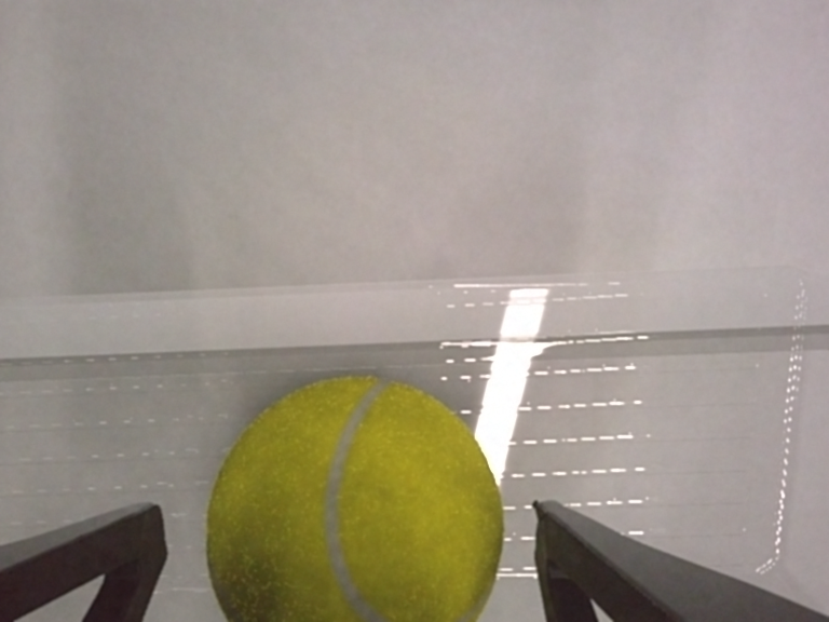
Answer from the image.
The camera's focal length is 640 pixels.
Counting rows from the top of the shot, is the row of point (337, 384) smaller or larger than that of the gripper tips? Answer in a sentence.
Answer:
The row number is smaller for point (337, 384).
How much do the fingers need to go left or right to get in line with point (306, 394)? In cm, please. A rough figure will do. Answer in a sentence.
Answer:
The lateral move that lines the hand up with point (306, 394) is 1 centimetre to the left.
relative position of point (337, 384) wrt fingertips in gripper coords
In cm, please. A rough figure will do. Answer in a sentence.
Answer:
Expressed in the hand's own frame, the displacement to point (337, 384) is 0 centimetres to the left, 3 centimetres up and 1 centimetre forward.
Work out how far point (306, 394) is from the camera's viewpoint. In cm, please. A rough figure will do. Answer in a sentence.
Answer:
The distance between the camera and point (306, 394) comes out to 14 centimetres.
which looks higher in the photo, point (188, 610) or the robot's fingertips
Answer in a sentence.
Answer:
In the photo, the robot's fingertips appear higher than point (188, 610).
